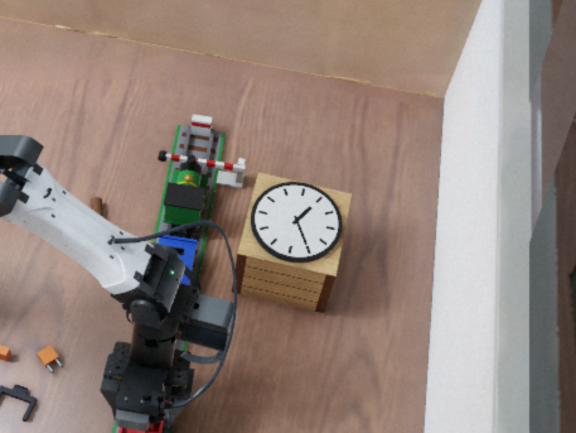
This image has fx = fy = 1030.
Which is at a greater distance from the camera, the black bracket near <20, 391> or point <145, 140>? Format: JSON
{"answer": "point <145, 140>"}

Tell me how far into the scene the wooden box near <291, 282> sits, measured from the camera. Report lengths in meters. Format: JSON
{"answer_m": 1.51}

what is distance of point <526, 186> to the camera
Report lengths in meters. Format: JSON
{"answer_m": 1.26}

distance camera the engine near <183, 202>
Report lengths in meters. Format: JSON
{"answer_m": 1.54}

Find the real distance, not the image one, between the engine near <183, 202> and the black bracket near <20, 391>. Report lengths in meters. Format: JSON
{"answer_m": 0.35}

